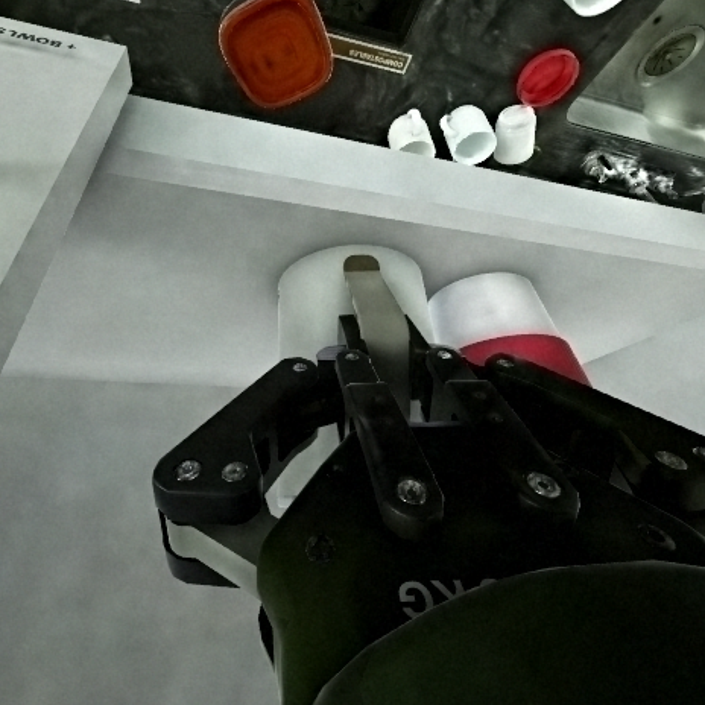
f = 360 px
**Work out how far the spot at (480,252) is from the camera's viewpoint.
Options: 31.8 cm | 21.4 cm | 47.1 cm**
21.4 cm

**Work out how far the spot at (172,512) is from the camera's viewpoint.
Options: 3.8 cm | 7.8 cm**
7.8 cm

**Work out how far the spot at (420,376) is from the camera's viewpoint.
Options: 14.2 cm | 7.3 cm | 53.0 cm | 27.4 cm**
14.2 cm

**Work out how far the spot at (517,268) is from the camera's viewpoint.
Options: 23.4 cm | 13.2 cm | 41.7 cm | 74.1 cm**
23.4 cm

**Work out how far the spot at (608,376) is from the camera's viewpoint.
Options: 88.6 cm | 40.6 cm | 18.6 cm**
40.6 cm

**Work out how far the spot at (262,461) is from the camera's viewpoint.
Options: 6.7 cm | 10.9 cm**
10.9 cm

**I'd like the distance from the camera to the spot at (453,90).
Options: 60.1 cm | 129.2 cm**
60.1 cm

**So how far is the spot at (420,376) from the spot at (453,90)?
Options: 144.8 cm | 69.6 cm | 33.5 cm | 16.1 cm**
69.6 cm

